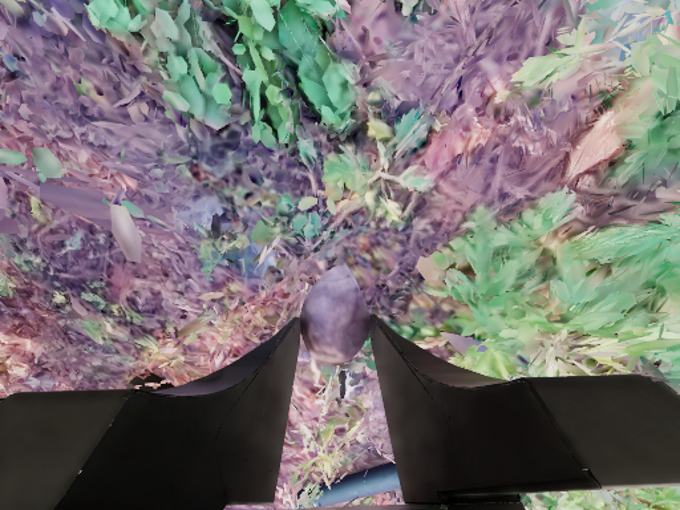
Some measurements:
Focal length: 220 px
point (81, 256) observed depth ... 9.1 inches
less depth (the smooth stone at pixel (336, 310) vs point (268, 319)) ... the smooth stone at pixel (336, 310)
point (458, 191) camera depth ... 6.7 inches
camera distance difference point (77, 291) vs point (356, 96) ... 3.8 inches
